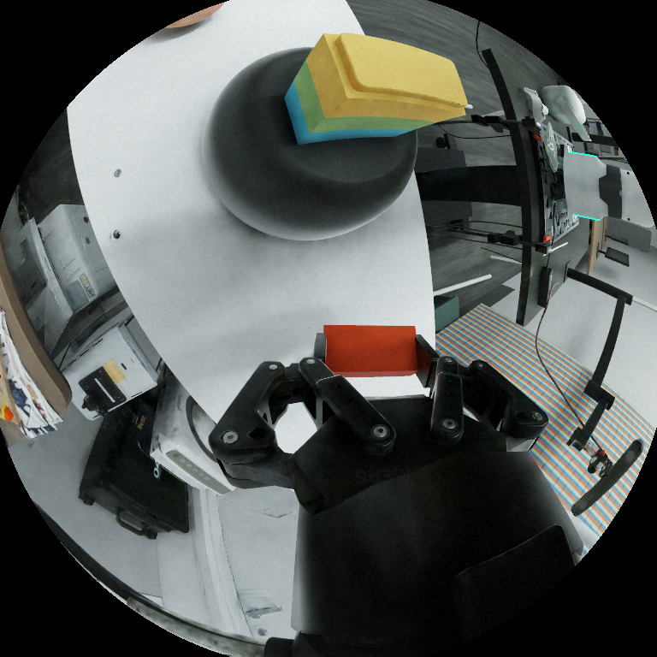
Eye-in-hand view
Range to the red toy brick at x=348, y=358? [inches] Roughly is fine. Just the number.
6
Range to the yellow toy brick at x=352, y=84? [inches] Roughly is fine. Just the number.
2
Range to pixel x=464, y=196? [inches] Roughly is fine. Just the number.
18
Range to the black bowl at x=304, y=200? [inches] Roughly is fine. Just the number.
5
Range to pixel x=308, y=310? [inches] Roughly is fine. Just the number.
8
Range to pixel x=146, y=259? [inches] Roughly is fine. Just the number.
6
